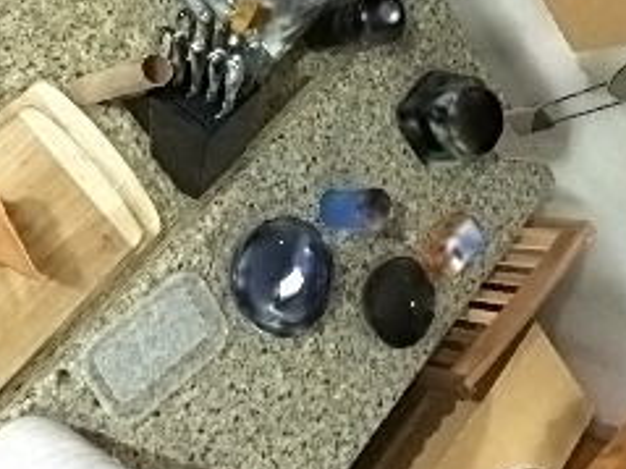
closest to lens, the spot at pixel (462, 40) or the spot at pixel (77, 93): The spot at pixel (77, 93)
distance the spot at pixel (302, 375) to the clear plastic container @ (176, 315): 0.26 metres
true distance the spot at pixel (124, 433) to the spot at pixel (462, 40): 0.94 metres
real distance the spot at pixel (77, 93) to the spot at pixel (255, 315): 0.45 metres
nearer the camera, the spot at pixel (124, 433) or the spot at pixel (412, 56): The spot at pixel (124, 433)
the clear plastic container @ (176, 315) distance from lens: 1.32 metres
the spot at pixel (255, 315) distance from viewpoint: 1.38 metres
